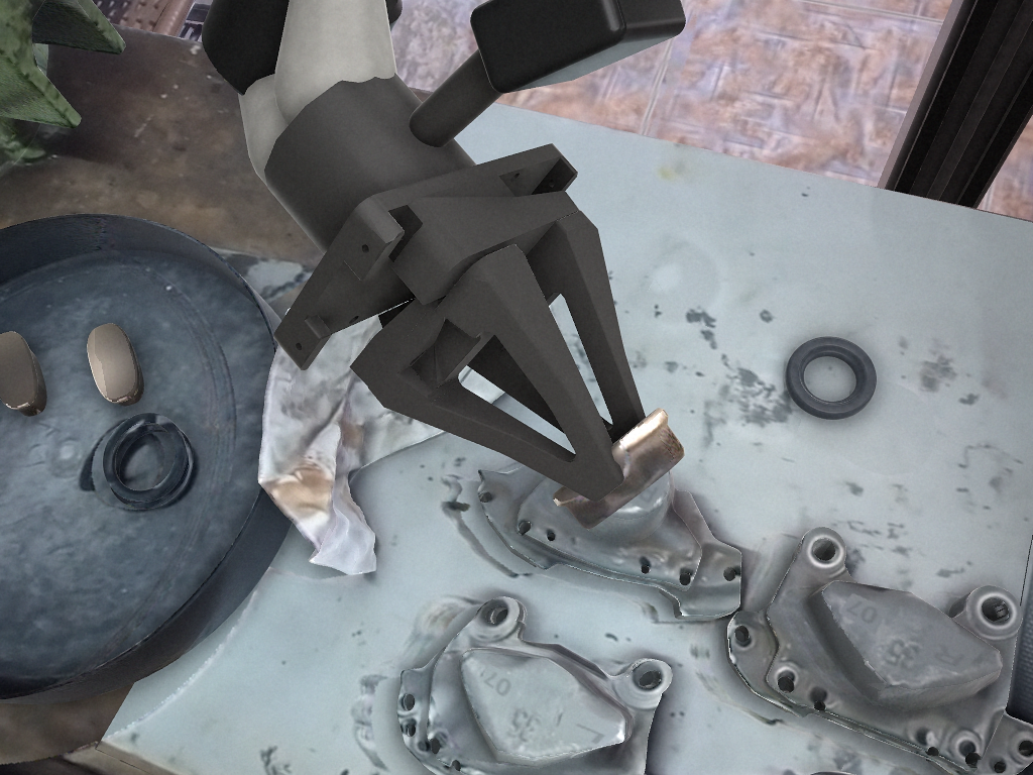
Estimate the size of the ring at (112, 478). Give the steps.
True size ~ 5.0 cm
Opposite edges: (144, 412), (144, 502)
Apparent size = 502 - 412 = 90 px
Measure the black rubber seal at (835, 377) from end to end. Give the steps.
True size ~ 4.5 cm
Opposite edges: (784, 377), (876, 377)
Apparent size = 876 - 784 = 92 px
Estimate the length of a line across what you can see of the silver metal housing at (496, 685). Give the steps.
True size ~ 11.9 cm
Opposite edges: (400, 685), (668, 685)
Apparent size = 668 - 400 = 268 px
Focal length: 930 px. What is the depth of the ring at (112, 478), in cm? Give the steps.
Depth = focal length * true size / apparent size = 930 * 5.0 / 90 = 51.7 cm
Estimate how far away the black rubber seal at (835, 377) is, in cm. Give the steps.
Depth = focal length * true size / apparent size = 930 * 4.5 / 92 = 45.5 cm
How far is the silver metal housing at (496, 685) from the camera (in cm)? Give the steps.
Depth = focal length * true size / apparent size = 930 * 11.9 / 268 = 41.3 cm
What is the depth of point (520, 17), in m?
0.232
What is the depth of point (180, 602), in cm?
46.2
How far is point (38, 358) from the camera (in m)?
0.530
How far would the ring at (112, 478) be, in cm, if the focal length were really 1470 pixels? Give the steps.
Depth = focal length * true size / apparent size = 1470 * 5.0 / 90 = 81.7 cm
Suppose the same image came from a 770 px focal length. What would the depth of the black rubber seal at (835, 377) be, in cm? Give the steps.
Depth = focal length * true size / apparent size = 770 * 4.5 / 92 = 37.7 cm
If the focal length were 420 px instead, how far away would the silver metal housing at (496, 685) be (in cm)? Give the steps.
Depth = focal length * true size / apparent size = 420 * 11.9 / 268 = 18.6 cm
